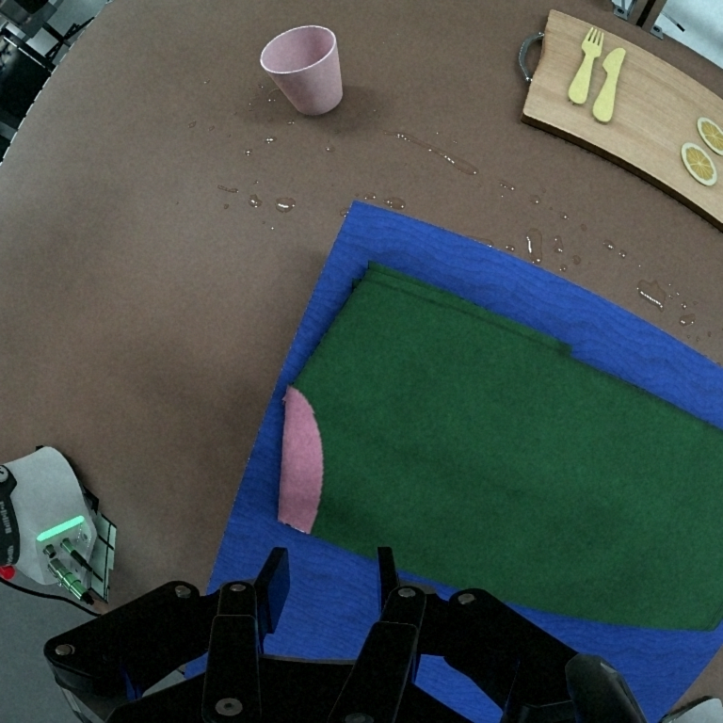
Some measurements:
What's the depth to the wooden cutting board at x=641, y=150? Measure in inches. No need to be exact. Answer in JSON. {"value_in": 11}
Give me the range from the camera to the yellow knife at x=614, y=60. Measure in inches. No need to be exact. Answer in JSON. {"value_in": 11}
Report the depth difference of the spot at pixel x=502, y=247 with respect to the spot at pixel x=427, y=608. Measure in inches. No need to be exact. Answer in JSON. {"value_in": 9}
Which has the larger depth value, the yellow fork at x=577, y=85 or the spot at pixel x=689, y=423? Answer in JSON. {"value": "yellow fork at x=577, y=85"}
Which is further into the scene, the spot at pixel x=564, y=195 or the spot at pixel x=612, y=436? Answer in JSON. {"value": "spot at pixel x=564, y=195"}
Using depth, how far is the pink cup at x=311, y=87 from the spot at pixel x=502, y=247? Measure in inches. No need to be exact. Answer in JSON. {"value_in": 10}
